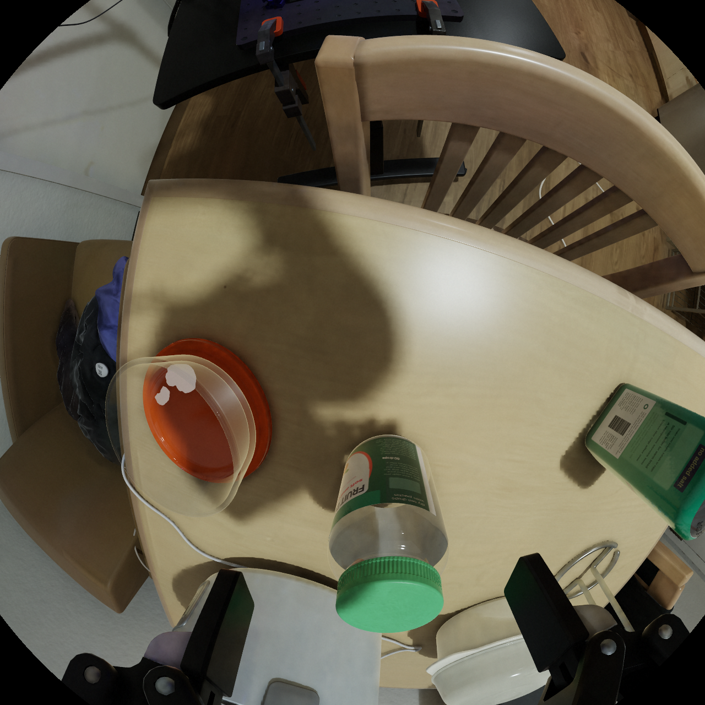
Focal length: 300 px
Say the depth of the large green bottle @ [657, 449]. I need it in inches. 6.0
How much deeper does the white container @ [480, 633] sit in the image than the wooden chair @ [628, 151], in inches? 4.6
Is the clear bowl @ [180, 428] less than 5 in from the camera? Reply YES or NO. NO.
How far would I have to move to get from the silver paper towel holder @ [606, 543] to the clear bowl @ [180, 428] in a straight line, in inches? 23.0
Depth estimate for the point at [29, 409], please. I need it in inches. 21.4
